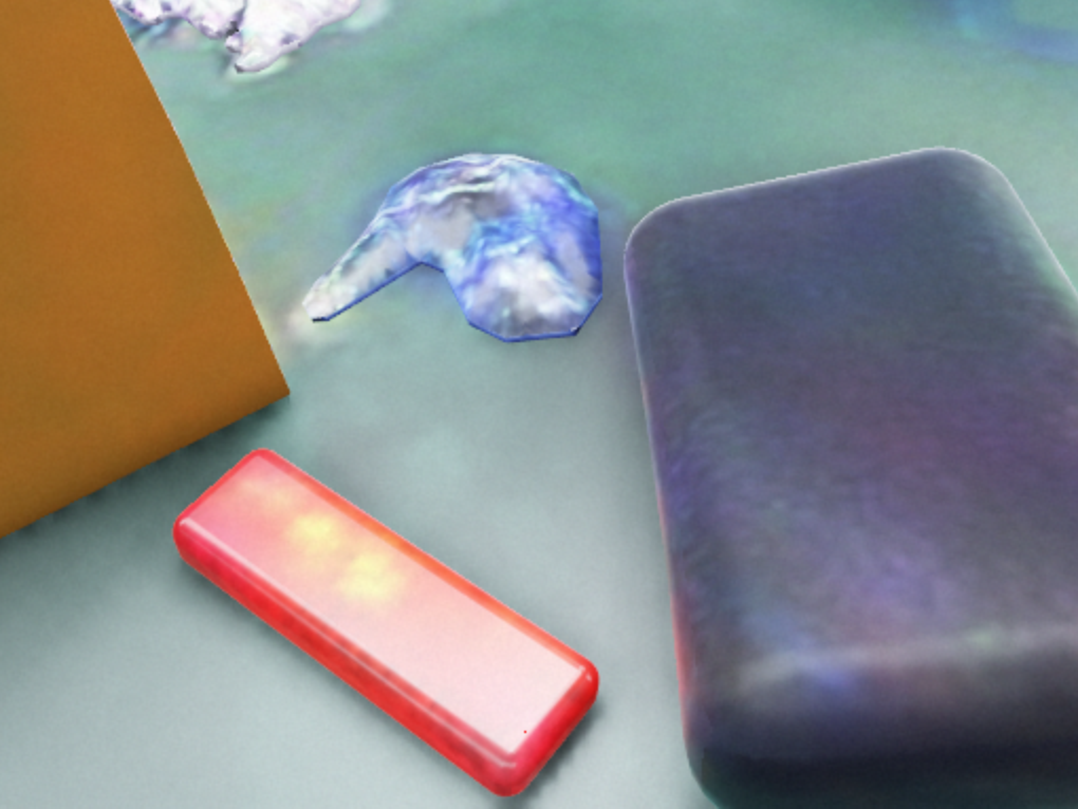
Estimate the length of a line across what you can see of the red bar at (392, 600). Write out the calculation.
Real span ≈ 2.5 cm
Endpoints: (336, 675), (428, 553)
Span in the image = √((428 - 336)² + (675 - 553)²) = 153 px
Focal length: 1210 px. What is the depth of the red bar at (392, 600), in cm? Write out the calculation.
Distance = focal length × real span / span in the image = 1210 × 2.5 / 153 = 19.8 cm
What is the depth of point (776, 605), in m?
0.160
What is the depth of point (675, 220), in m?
0.235
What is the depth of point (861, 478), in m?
0.176
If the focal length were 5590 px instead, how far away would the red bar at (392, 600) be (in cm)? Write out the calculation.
Distance = focal length × real span / span in the image = 5590 × 2.5 / 153 = 91.3 cm
